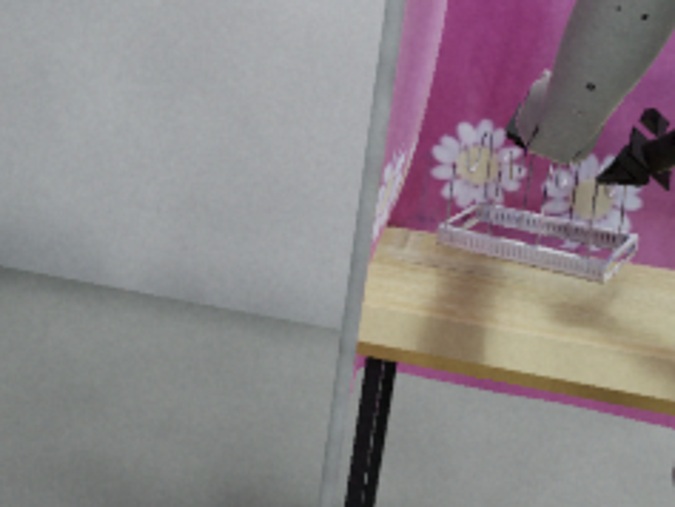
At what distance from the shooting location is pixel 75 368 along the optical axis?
120.91 inches

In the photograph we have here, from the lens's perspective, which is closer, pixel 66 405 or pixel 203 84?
pixel 66 405

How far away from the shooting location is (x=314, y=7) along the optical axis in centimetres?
323.2

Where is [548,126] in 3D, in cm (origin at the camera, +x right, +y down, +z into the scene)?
(26.1, -16.4, 144.2)

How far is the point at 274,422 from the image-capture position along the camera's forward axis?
2.946 meters

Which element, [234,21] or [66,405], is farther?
[234,21]

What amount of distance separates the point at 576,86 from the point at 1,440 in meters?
1.877

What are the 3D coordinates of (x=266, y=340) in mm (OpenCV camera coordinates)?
(-244, 283, 3428)

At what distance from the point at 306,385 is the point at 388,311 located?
1.310m

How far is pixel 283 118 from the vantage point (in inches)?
132.40

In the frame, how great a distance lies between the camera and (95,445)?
8.856 feet

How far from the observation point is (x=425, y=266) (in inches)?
84.44

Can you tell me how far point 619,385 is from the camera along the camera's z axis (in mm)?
1755

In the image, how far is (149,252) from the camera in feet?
11.802

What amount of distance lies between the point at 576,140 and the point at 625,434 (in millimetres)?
1908

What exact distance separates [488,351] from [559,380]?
0.399 ft

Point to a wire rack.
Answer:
[576, 232]
